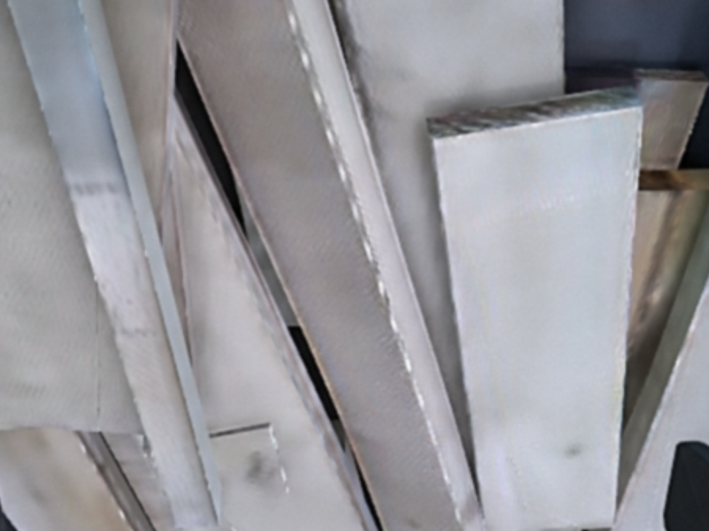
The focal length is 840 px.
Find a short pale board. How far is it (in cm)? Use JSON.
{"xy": [575, 161], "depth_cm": 25.8}
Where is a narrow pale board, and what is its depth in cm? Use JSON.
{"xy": [326, 233], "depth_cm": 28.3}
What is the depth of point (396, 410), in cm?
33.9
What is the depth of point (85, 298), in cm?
25.8
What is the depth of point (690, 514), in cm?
10.4
